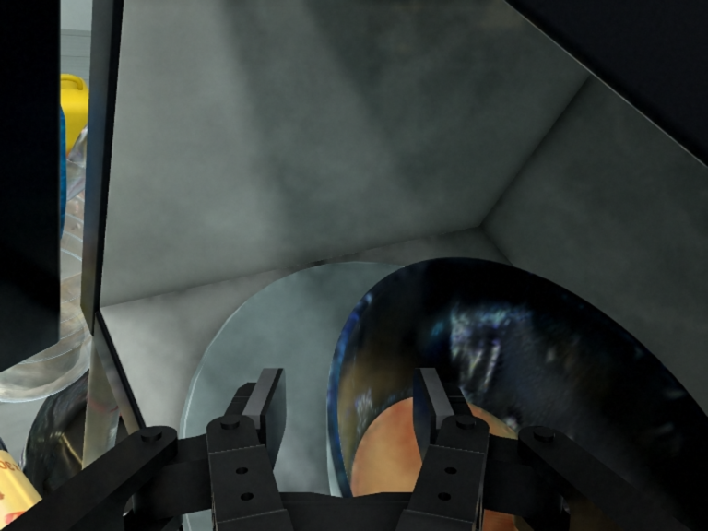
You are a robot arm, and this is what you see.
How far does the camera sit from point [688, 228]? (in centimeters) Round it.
30 cm
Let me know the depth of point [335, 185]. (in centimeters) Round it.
27 cm
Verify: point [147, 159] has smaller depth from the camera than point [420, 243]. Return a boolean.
True
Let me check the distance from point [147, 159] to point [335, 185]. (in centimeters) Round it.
10 cm
